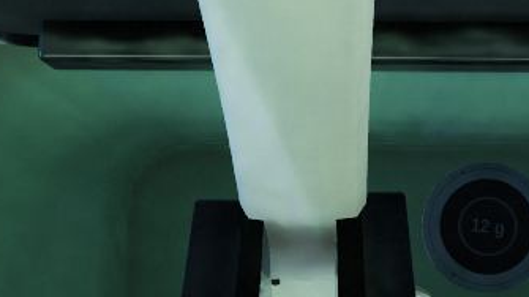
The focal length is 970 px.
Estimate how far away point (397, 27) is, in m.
0.217
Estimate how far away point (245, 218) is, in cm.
9.9
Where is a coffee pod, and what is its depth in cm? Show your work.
Pixel: (510, 223)
Opposite edges: (487, 161), (487, 292)
Size in the image = 292 − 161 = 131 px
Physical size ≈ 5.1 cm
Depth = focal length × physical size ÷ size in the image = 970 × 5.1 ÷ 131 = 37.8 cm
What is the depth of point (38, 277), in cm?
30.7
